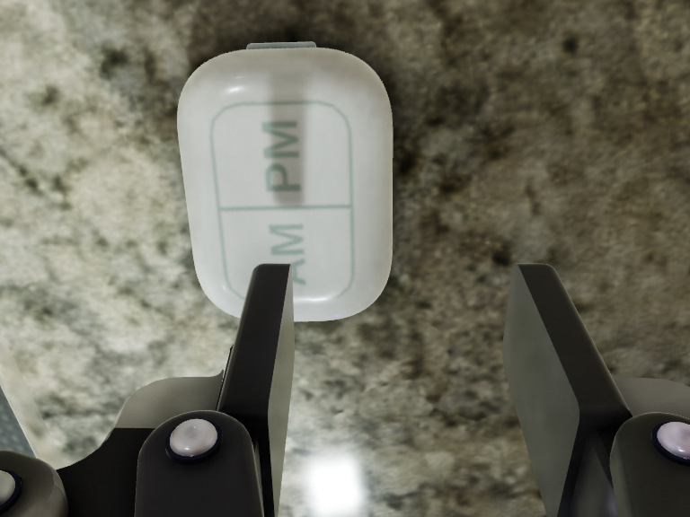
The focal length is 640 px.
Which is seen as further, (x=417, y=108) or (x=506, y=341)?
(x=417, y=108)

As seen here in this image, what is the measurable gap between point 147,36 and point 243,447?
0.341 feet

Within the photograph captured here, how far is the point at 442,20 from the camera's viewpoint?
0.446 feet

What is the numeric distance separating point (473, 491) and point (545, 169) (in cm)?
9.6

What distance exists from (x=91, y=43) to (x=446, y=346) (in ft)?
0.365

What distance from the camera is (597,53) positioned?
0.138 metres

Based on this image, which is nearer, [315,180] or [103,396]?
[315,180]

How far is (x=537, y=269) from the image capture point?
103mm

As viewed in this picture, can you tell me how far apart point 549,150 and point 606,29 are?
2.8cm

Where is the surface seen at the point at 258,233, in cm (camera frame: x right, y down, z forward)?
(-1.8, -0.5, 13.1)

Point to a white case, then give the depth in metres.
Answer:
(319, 175), 0.126 metres

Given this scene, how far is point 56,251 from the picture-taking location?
0.157m

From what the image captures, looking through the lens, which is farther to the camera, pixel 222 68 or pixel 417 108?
pixel 417 108

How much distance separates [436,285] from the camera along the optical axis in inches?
6.29

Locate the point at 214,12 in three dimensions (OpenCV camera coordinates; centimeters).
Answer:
(-2.8, -5.3, 13.6)

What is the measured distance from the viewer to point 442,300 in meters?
0.161

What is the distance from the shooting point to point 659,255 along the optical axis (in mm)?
156

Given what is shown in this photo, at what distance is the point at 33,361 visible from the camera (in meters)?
0.170
